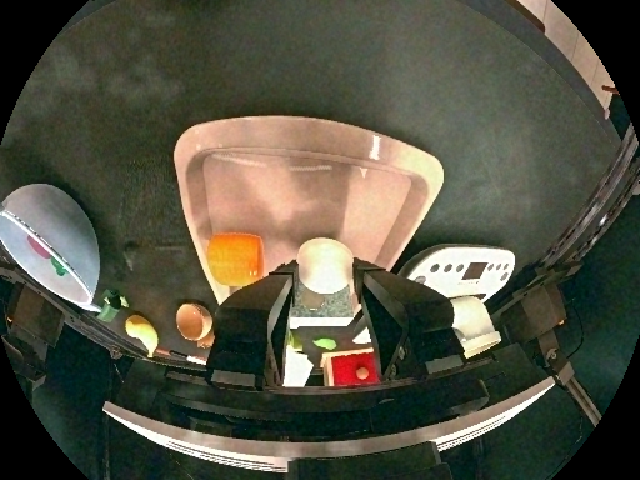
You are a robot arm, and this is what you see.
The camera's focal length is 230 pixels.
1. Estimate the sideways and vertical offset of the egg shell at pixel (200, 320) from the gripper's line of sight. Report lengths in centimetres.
left: 14.9 / down: 12.3
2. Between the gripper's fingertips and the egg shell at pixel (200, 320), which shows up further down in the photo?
the egg shell at pixel (200, 320)
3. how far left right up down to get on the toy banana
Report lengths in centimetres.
left: 26.1 / down: 14.4
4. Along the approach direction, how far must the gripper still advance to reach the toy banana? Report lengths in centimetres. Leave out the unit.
2.9
